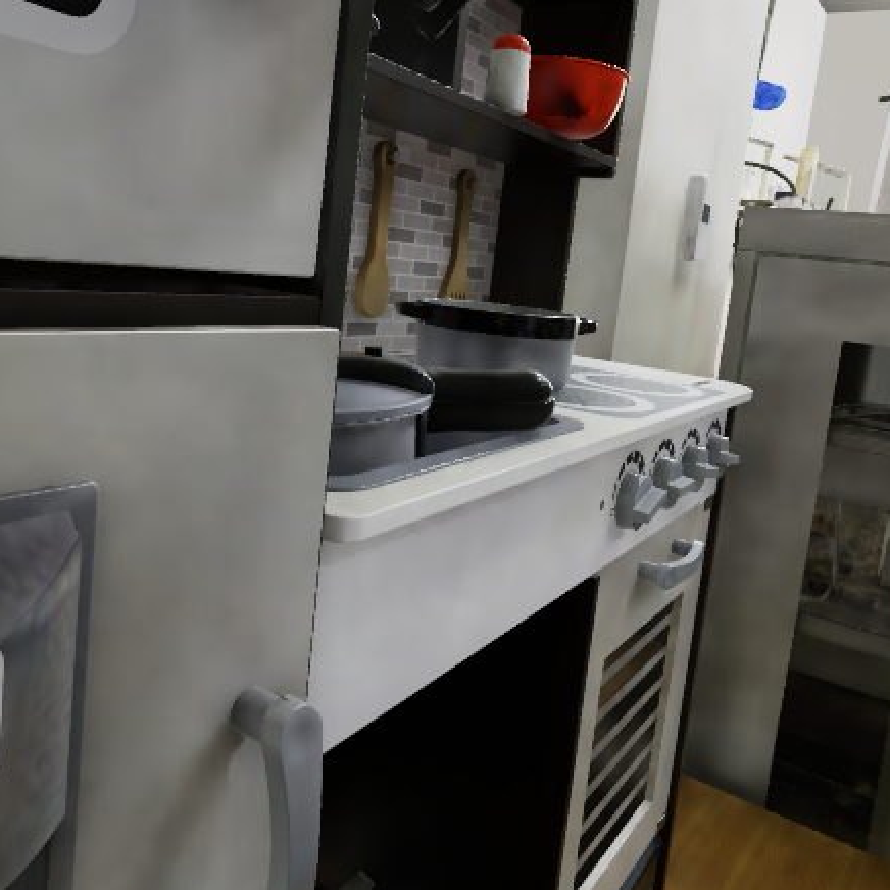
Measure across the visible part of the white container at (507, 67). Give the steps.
True size ~ 5.6 cm
Opposite edges: (504, 109), (511, 35)
Apparent size = sqrt((511 - 504)**2 + (109 - 35)**2) = 74 px
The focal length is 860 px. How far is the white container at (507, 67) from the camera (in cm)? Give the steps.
Depth = focal length * true size / apparent size = 860 * 5.6 / 74 = 65.1 cm
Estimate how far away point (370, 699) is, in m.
0.352
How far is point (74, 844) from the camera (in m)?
0.218
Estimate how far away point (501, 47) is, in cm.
65.4
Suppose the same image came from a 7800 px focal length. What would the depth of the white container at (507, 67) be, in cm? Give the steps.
Depth = focal length * true size / apparent size = 7800 * 5.6 / 74 = 590.3 cm
